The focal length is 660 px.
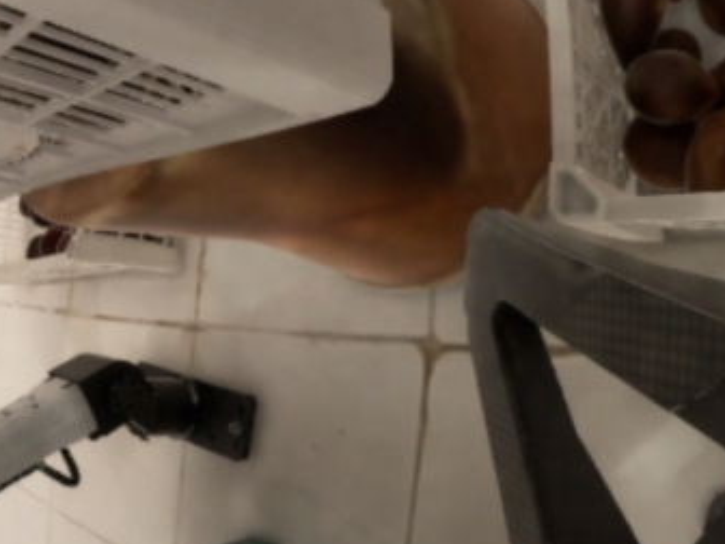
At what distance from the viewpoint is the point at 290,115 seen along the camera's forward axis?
20.9cm

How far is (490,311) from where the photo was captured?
0.09 m

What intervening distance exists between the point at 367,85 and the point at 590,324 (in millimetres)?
137

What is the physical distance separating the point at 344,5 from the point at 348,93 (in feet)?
0.09

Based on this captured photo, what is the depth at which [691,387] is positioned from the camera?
0.05 meters

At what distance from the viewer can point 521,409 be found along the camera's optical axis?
86 millimetres

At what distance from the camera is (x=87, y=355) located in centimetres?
61.7

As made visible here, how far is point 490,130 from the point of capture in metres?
0.41

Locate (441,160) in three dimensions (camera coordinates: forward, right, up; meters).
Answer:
(0.397, 0.049, 0.066)

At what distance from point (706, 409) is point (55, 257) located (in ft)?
2.35

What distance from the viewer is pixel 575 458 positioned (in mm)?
83

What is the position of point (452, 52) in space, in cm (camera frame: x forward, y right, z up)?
(36.8, 5.5, 12.4)

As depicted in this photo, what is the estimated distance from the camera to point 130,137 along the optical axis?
25.9 cm

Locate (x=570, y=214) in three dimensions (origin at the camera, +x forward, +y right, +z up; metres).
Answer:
(0.334, 0.109, 0.027)

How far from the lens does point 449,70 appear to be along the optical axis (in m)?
0.37

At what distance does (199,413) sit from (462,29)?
1.555 feet
